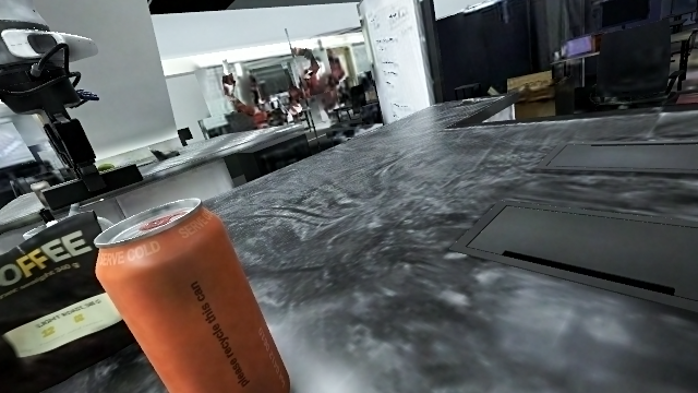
<question>Find the depth of the orange drink can seen at (204, 337).
(A) 166 mm
(B) 261 mm</question>
<answer>A</answer>
<question>What's the distance from my viewpoint to pixel (160, 358)?
(A) 86 mm
(B) 165 mm
(C) 315 mm</question>
<answer>B</answer>
<question>Range to pixel (212, 392)?
(A) 94 mm
(B) 50 mm
(C) 175 mm</question>
<answer>C</answer>
<question>What is the distance between the camera and pixel (155, 290)?
(A) 151 mm
(B) 88 mm
(C) 30 mm
(D) 51 mm</question>
<answer>A</answer>
<question>By what amount is pixel (623, 258) deeper than pixel (237, 298)?
(A) 176 mm
(B) 88 mm</question>
<answer>B</answer>
<question>Report the depth value at pixel (662, 165).
(A) 401 mm
(B) 260 mm</question>
<answer>A</answer>
<question>How far is pixel (237, 298) to the orange drink can seen at (204, 337)?
(A) 25 mm
(B) 14 mm</question>
<answer>A</answer>
